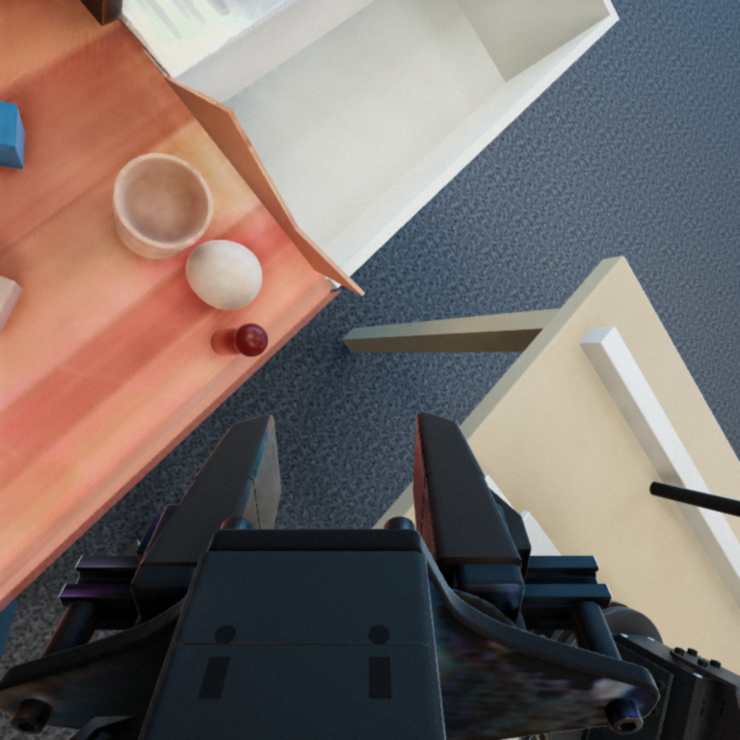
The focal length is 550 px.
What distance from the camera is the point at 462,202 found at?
1.056 m

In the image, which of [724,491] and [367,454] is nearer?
[724,491]

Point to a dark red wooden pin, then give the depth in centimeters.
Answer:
(232,343), 29.6 centimeters

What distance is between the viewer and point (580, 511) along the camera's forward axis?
0.435 m

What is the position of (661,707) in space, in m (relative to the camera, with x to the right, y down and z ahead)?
(0.138, 0.160, 0.263)

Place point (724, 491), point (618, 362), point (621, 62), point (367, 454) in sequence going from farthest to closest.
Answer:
1. point (621, 62)
2. point (367, 454)
3. point (724, 491)
4. point (618, 362)

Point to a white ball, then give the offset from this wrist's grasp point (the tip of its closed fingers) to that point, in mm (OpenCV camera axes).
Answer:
(224, 275), offset (-71, -74, 156)

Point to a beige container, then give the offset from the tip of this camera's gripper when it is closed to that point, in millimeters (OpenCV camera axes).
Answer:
(158, 228), offset (-102, -96, 145)

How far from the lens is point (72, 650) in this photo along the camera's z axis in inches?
3.28

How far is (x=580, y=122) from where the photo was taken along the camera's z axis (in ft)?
3.902

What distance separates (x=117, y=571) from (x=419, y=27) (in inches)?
22.82

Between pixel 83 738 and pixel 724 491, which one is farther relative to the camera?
pixel 724 491

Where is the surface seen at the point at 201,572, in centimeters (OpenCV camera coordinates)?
(-1.9, 2.3, 6.4)

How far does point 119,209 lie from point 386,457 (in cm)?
78.5

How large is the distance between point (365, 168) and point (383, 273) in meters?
0.467

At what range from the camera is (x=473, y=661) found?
0.080 m

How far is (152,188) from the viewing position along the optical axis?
0.284 metres

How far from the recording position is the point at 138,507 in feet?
2.657

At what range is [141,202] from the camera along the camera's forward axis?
28.2 centimetres

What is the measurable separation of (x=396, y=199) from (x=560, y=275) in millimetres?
828
